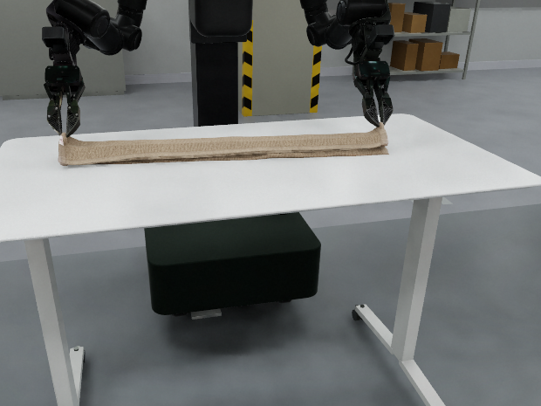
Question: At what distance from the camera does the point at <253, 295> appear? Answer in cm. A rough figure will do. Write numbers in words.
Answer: One hundred seventy-seven centimetres.

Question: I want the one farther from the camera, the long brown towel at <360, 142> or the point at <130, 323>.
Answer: The point at <130, 323>.

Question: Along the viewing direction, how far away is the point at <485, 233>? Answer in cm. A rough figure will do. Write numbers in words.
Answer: Two hundred sixty-one centimetres.

